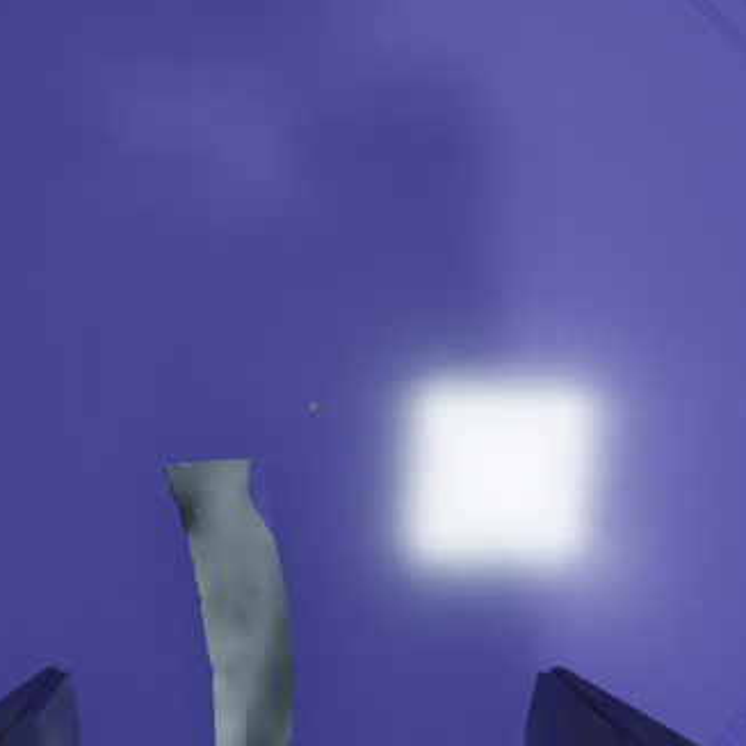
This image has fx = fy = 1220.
<question>the spot at [224, 578] less than 3 centimetres from the end effector fingertips
(1) No
(2) Yes</question>
<answer>(2) Yes</answer>
